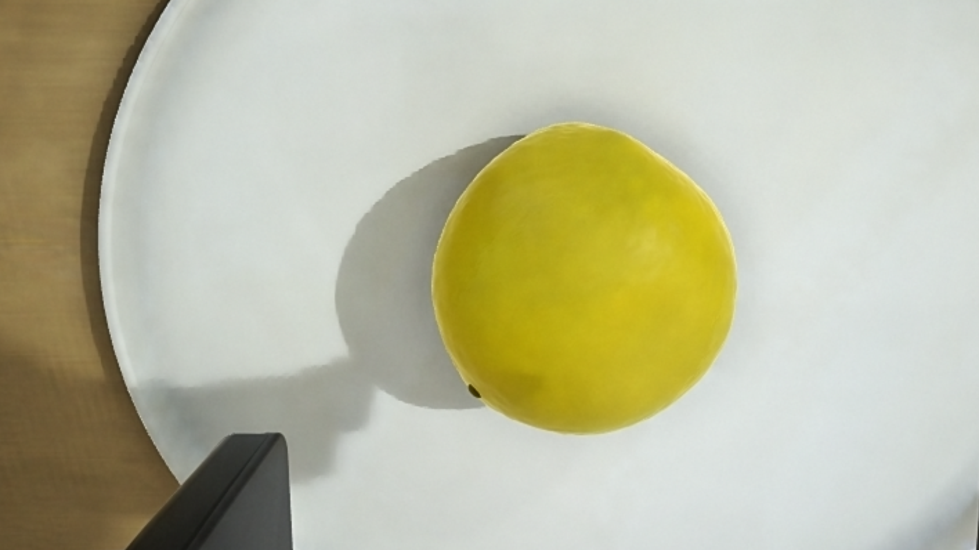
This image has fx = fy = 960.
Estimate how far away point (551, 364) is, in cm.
20.2
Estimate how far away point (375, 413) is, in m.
0.28
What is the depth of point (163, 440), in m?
0.27
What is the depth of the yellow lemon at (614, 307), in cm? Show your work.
Real size ~ 6.7 cm
Endpoints: (456, 202), (708, 370)
Size in pixels = sqrt((708 - 456)**2 + (370 - 202)**2) = 303 px
Distance from the camera = focal length * real size / size in pixels = 960 * 6.7 / 303 = 21.2 cm
